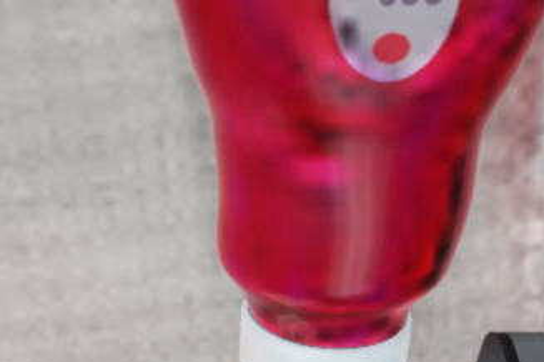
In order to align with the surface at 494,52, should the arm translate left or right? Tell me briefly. Right, judging by the image.
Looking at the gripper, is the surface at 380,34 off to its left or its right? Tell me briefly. Right, as far as I can tell.
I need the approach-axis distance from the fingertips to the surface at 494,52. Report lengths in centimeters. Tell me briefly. Roughly 5.0 cm ahead of the tips.
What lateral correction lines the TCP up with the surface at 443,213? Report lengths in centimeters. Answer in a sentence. It's 5.0 cm to the right.
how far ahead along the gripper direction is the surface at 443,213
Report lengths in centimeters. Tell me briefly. 4.3 cm more.
